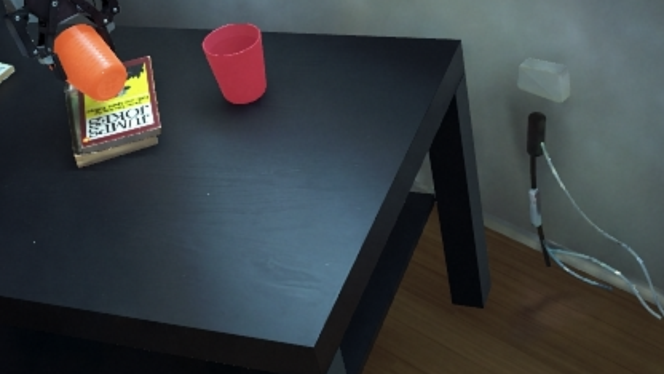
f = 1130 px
In this image, the depth of the orange cup at (77, 50) is roughly 140 cm.
The z-distance from the camera to the red cup at (245, 47) is 147 cm.
From where the picture was taken, the surface at (26, 93) is about 158 cm away.
The distance from the camera to the surface at (265, 331) is 114 cm.
For the surface at (214, 214) versus the surface at (466, 131), the deeper object is the surface at (466, 131).
The surface at (324, 48) lies at roughly 153 cm from the camera.
In this image, the depth of the surface at (356, 346) is roughly 142 cm.
